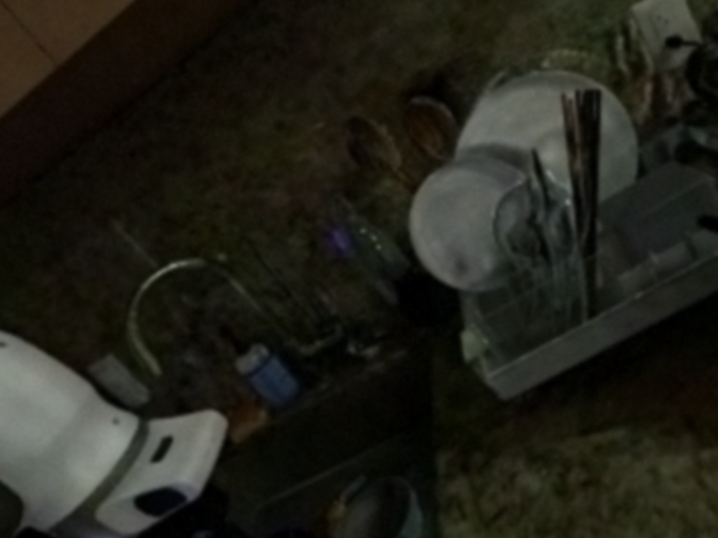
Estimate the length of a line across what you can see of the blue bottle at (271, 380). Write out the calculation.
Real size ≈ 12.9 cm
Edge pixels: (247, 354), (291, 402)
Size in pixels = sqrt((291 - 247)^2 + (402 - 354)^2) = 65 px
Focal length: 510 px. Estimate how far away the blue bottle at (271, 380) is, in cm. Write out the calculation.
Depth = focal length * real size / size in pixels = 510 * 12.9 / 65 = 101.2 cm
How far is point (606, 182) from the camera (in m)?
0.759
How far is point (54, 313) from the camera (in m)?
1.017
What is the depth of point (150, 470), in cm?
34.5
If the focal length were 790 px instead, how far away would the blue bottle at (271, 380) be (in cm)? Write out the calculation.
Depth = focal length * real size / size in pixels = 790 * 12.9 / 65 = 156.8 cm
